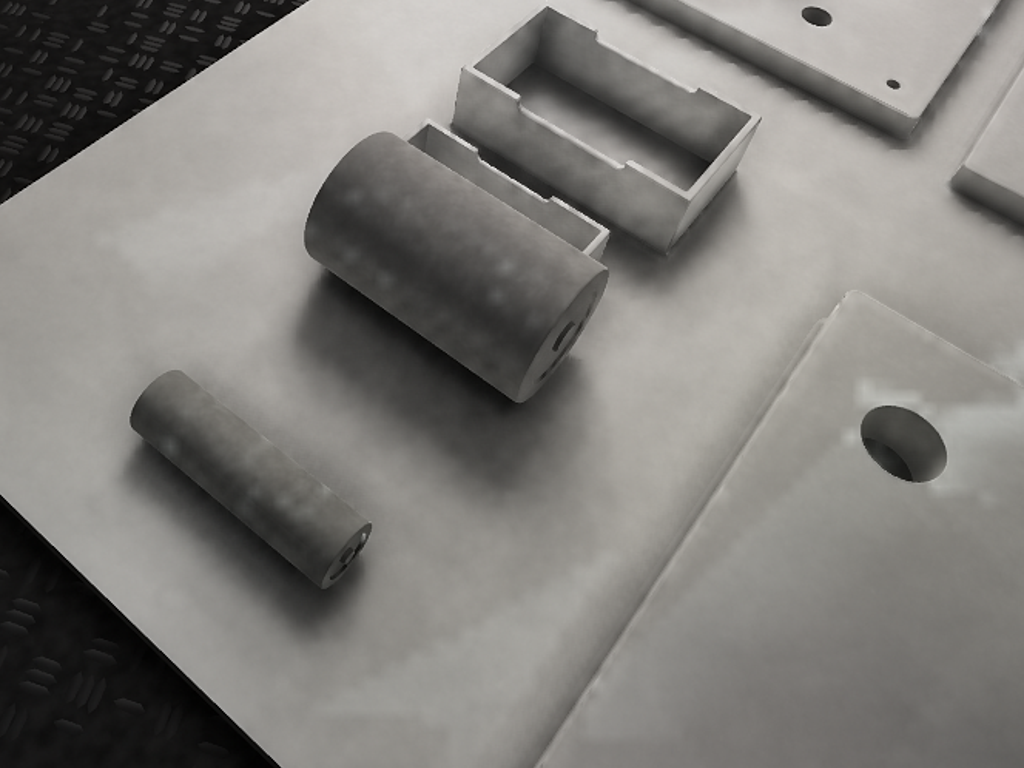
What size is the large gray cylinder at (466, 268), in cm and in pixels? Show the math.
Real span ~ 6.2 cm
Edges: (330, 173), (573, 343)
Apparent span = sqrt((573 - 330)**2 + (343 - 173)**2) = 297 px
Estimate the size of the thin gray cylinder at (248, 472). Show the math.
Real span ~ 5.2 cm
Edges: (147, 387), (353, 561)
Apparent span = sqrt((353 - 147)**2 + (561 - 387)**2) = 270 px
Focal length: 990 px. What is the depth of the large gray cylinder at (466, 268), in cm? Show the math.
Depth = focal length * real span / apparent span = 990 * 6.2 / 297 = 20.7 cm
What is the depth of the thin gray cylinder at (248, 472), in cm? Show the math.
Depth = focal length * real span / apparent span = 990 * 5.2 / 270 = 19.1 cm
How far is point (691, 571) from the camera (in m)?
0.179
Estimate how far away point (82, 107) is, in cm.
26.9
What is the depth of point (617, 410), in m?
0.214
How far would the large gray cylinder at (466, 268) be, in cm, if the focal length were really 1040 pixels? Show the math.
Depth = focal length * real span / apparent span = 1040 * 6.2 / 297 = 21.7 cm
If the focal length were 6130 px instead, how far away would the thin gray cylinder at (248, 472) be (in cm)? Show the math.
Depth = focal length * real span / apparent span = 6130 * 5.2 / 270 = 118.1 cm
